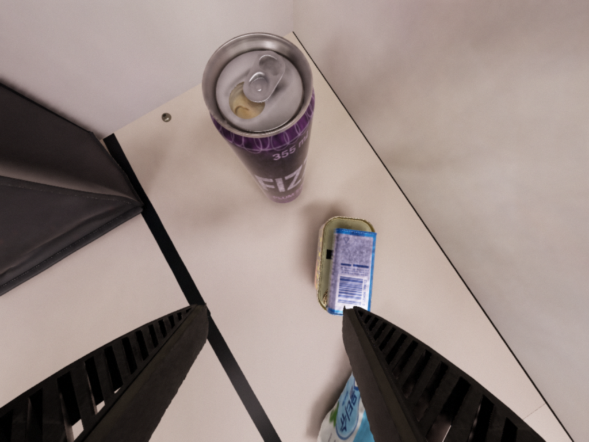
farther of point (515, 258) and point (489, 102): point (515, 258)
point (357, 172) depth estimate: 0.24 m
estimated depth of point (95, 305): 0.22 m
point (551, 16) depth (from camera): 0.08 m
